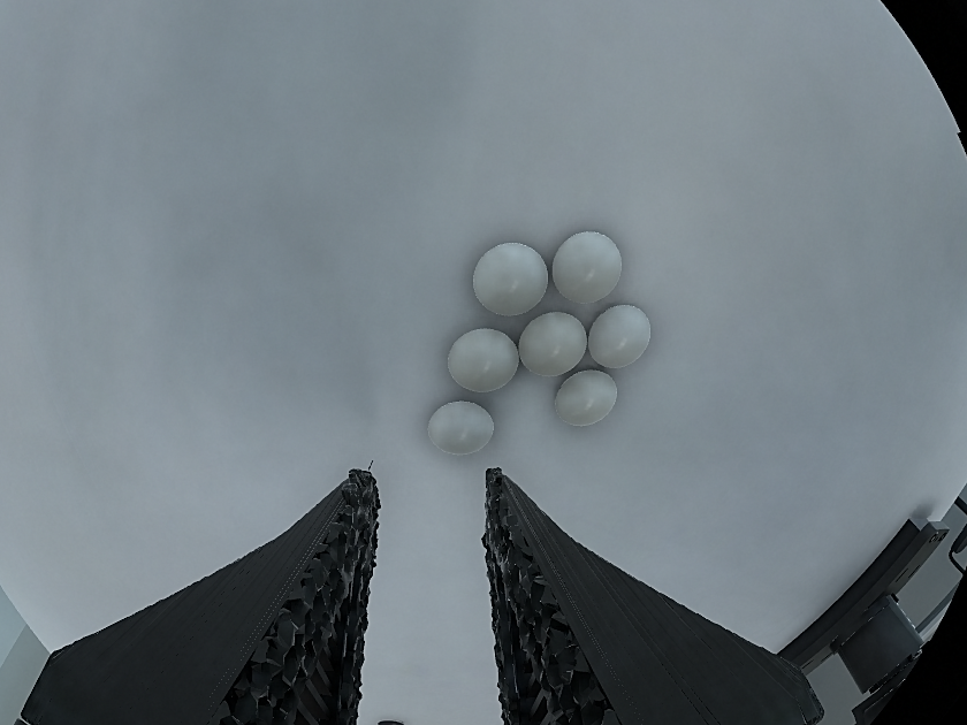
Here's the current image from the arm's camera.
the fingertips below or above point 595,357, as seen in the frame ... Below.
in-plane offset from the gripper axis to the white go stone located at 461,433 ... 0.3 inches right, then 0.2 inches up.
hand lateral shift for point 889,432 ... 8.5 inches right.
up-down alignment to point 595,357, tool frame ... 1.0 inches up.
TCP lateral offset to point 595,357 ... 1.6 inches right.
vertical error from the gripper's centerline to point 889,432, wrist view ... 1.1 inches down.
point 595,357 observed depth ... 4.1 inches.
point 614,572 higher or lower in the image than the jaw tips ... Lower.
